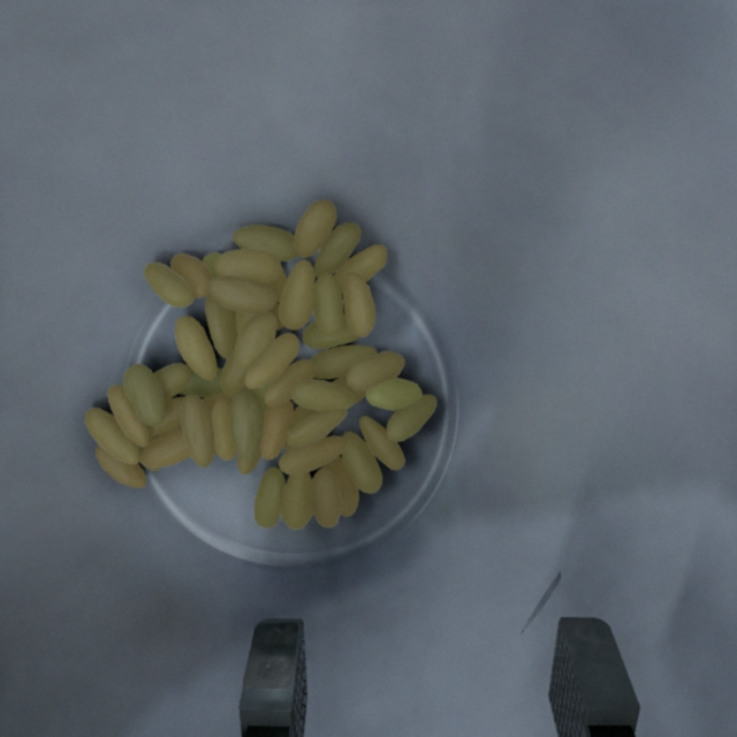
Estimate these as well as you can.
- Give the depth of the surface at (134, 395) relative to the camera.
- 207 mm.
- Is it the surface at (644, 342) or the surface at (195, 212) that's farther from the camera?
- The surface at (195, 212).
- Can you tell how far the surface at (413, 430) is from the camera?
- 220 mm.
